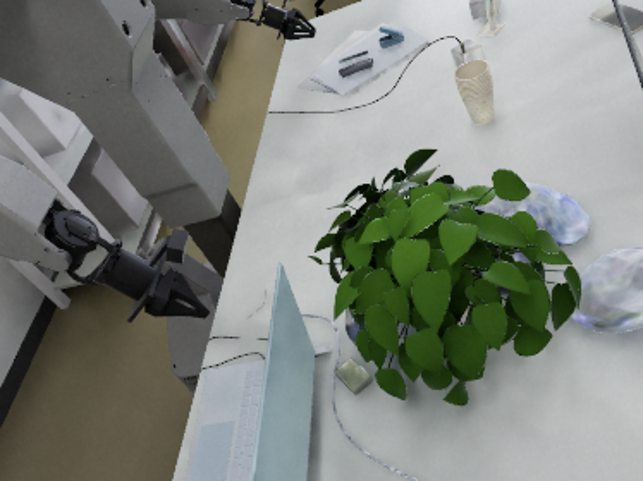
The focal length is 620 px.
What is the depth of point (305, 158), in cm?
164.8
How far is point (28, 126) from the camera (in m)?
2.493
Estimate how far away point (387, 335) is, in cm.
90.2
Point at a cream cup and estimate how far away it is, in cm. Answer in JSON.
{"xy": [475, 90], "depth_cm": 136.2}
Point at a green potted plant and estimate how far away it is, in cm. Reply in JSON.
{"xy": [408, 279], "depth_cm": 89.2}
